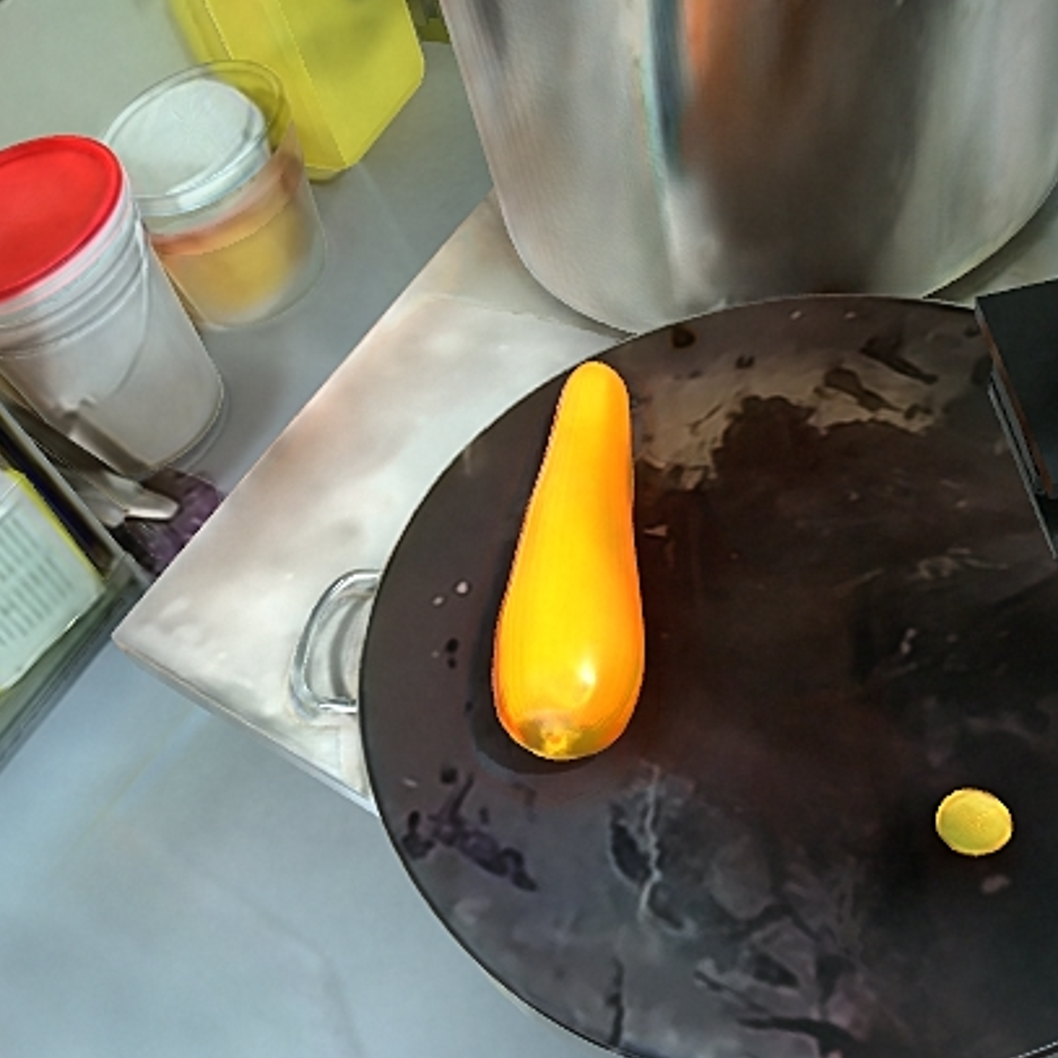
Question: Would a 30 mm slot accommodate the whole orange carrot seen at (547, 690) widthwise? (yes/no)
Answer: no

